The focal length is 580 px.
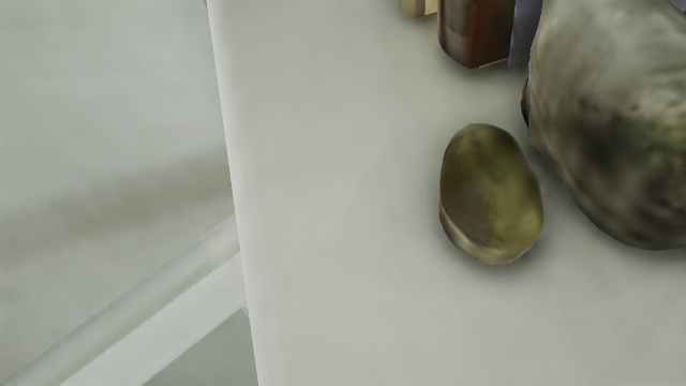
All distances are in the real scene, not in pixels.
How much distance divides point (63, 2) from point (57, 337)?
1.228ft

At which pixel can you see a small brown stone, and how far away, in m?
[479,167], 0.149 m

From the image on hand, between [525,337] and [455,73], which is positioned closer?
[525,337]

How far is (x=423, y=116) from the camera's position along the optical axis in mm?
197

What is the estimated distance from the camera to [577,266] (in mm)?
159

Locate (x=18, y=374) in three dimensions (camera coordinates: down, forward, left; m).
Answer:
(0.097, 0.313, 0.174)

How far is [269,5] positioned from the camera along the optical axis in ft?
0.801

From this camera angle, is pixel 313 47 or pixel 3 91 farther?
pixel 3 91

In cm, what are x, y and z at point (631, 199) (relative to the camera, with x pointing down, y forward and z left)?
(0.2, 14.5, -7.2)

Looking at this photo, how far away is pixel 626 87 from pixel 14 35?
293 mm

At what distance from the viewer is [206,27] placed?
32.5 cm

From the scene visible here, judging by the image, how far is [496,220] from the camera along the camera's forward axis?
0.479 feet

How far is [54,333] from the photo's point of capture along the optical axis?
54.9cm

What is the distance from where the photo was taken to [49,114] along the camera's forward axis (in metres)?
0.346

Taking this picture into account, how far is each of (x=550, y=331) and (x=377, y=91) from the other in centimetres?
10.0

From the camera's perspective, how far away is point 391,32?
22.5 centimetres

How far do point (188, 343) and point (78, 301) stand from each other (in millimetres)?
205
